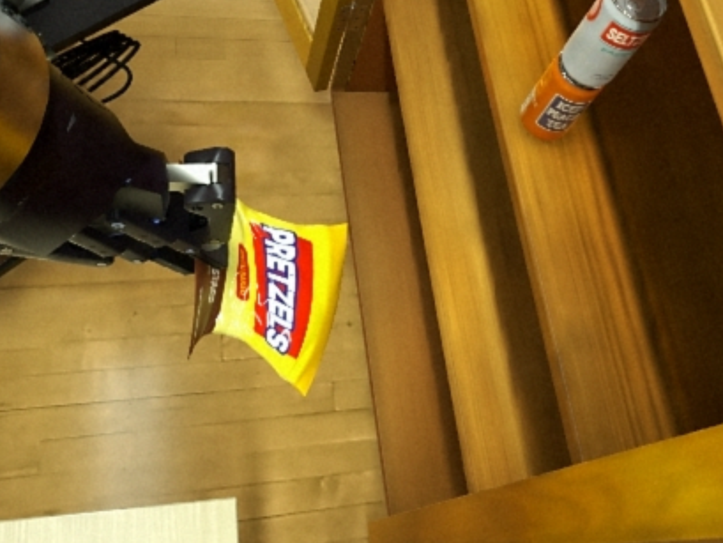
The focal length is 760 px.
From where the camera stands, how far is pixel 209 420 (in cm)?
141.0

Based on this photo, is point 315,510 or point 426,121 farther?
point 315,510

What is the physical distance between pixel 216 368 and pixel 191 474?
0.642ft

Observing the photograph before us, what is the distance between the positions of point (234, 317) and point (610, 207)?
519 millimetres

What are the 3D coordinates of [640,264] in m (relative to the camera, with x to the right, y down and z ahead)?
(0.301, -0.008, 0.801)

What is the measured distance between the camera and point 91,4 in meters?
0.82

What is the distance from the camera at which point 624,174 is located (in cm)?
84.1

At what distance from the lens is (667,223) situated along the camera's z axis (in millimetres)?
828

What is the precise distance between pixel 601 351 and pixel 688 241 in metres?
0.18

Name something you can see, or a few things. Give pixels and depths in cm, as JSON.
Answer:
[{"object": "seltzer can", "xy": [612, 23], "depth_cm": 65.5}, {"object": "orange drink can", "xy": [564, 96], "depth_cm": 75.3}, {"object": "yellow snack packet", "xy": [276, 294], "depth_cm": 45.1}]

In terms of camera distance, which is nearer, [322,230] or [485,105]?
[322,230]

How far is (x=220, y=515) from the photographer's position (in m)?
0.69

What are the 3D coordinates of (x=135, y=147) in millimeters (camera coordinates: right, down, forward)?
(-97, -53, 329)

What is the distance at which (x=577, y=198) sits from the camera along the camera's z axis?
0.82 m

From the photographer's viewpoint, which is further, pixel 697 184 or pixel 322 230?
pixel 697 184

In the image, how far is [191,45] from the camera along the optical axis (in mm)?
1695

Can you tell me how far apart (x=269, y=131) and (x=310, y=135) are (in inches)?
3.52

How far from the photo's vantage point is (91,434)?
1.36 meters
